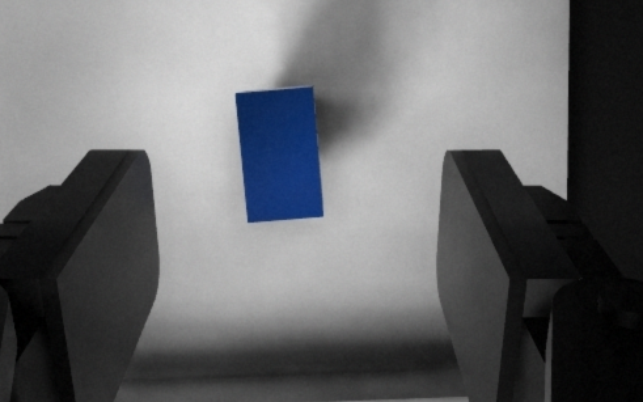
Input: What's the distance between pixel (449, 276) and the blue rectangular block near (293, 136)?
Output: 3.7 centimetres
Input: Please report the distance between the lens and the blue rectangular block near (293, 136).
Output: 12.5 centimetres
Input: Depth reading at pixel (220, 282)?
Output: 15.6 centimetres
